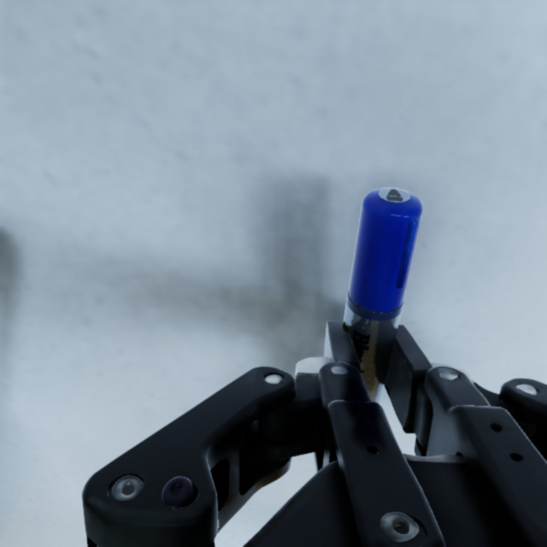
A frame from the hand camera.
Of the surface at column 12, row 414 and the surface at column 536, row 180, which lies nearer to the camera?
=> The surface at column 536, row 180.
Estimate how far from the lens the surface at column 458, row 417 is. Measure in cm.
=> ~9.8cm.
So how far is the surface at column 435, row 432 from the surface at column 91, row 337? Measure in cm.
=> ~14.8cm.
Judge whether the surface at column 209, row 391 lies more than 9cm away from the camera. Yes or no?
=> Yes.
